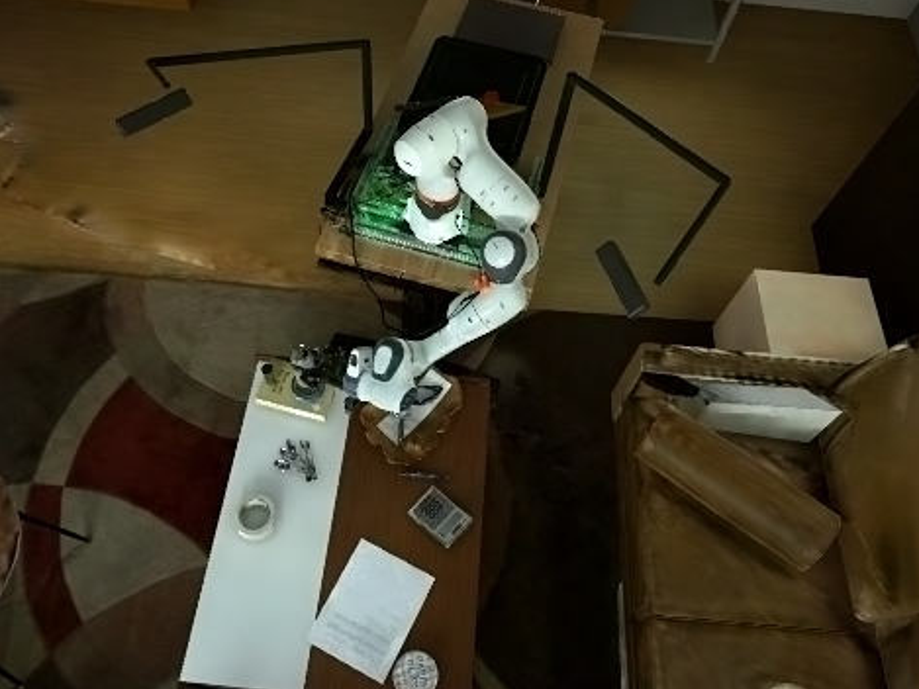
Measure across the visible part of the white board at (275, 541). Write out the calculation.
Real size ≈ 69.6 cm
Edge pixels: (241, 686), (306, 417)
Size in the image = √((306 - 241)² + (686 - 417)²) = 277 px
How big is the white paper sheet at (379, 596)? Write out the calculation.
Real size ≈ 27.5 cm
Edge pixels: (343, 661), (400, 560)
Size in the image = √((400 - 343)² + (661 - 560)²) = 116 px
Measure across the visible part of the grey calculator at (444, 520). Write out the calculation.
Real size ≈ 13.9 cm
Edge pixels: (420, 499), (460, 534)
Size in the image = √((460 - 420)² + (534 - 499)²) = 53 px
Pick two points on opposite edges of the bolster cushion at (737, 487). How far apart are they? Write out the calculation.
Real size ≈ 16.9 cm
Edge pixels: (719, 514), (757, 460)
Size in the image = √((757 - 719)² + (514 - 460)²) = 66 px
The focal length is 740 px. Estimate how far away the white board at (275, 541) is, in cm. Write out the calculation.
Depth = focal length · real size / size in the image = 740 · 69.6 / 277 = 185.9 cm
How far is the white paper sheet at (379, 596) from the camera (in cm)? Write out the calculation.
Depth = focal length · real size / size in the image = 740 · 27.5 / 116 = 175.4 cm
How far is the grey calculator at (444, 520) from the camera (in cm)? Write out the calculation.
Depth = focal length · real size / size in the image = 740 · 13.9 / 53 = 194.1 cm
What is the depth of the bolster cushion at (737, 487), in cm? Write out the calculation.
Depth = focal length · real size / size in the image = 740 · 16.9 / 66 = 189.5 cm
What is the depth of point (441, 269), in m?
2.03
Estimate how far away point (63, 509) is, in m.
2.35
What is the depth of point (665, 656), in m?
1.81
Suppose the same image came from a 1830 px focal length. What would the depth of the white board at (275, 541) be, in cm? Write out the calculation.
Depth = focal length · real size / size in the image = 1830 · 69.6 / 277 = 459.8 cm
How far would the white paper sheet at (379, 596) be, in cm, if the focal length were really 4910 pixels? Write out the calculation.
Depth = focal length · real size / size in the image = 4910 · 27.5 / 116 = 1164.0 cm
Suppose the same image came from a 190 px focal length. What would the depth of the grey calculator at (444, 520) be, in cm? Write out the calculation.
Depth = focal length · real size / size in the image = 190 · 13.9 / 53 = 49.8 cm
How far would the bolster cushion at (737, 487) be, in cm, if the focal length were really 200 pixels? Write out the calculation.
Depth = focal length · real size / size in the image = 200 · 16.9 / 66 = 51.2 cm
